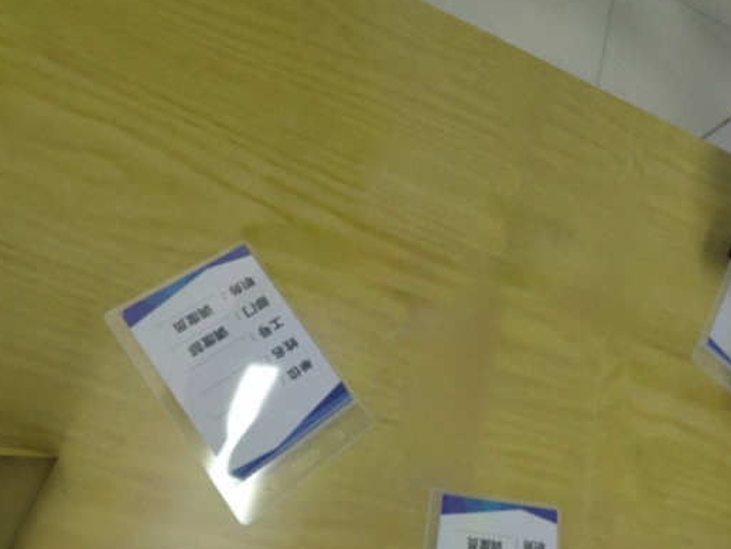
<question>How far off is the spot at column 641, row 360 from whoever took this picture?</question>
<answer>The spot at column 641, row 360 has a depth from the camera of 0.325 m.</answer>
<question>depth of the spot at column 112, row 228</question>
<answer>The camera sees the spot at column 112, row 228 at a depth of 0.286 m.</answer>
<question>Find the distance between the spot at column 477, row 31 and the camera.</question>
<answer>Measured from the camera, the spot at column 477, row 31 is 0.383 m away.</answer>
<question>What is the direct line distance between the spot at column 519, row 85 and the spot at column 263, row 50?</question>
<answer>Measured in 3D, the distance from the spot at column 519, row 85 to the spot at column 263, row 50 is 0.177 m.</answer>
